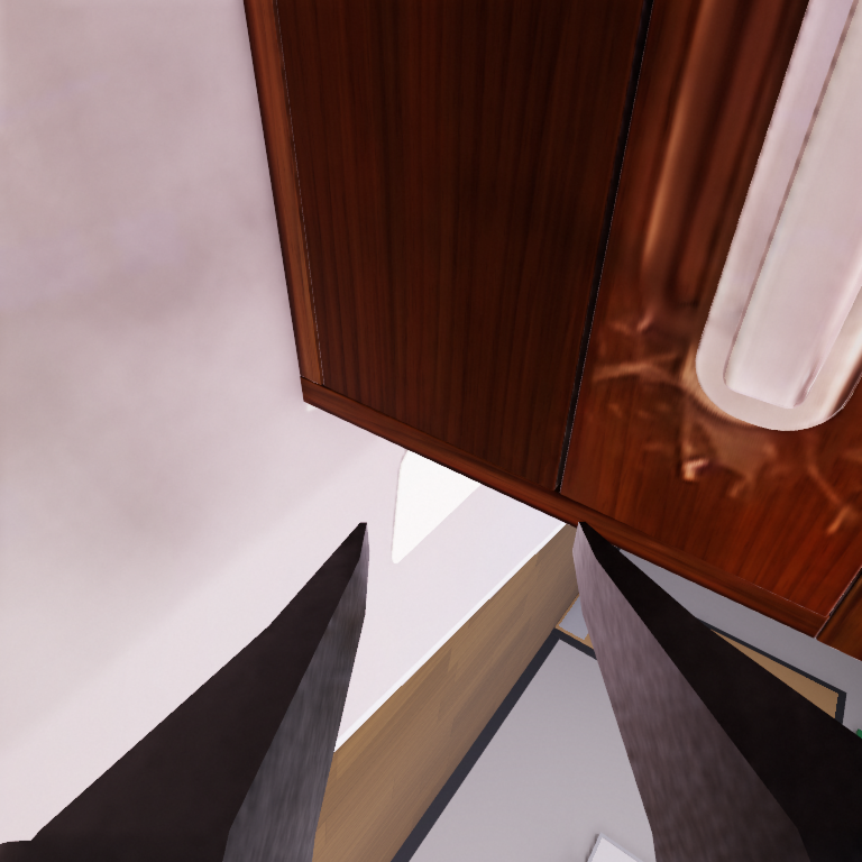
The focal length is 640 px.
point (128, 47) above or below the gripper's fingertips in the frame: above
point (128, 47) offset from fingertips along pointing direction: 8.7 cm
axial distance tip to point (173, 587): 5.6 cm
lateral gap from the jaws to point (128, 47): 8.5 cm left
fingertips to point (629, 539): 8.1 cm
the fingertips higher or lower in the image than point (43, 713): higher
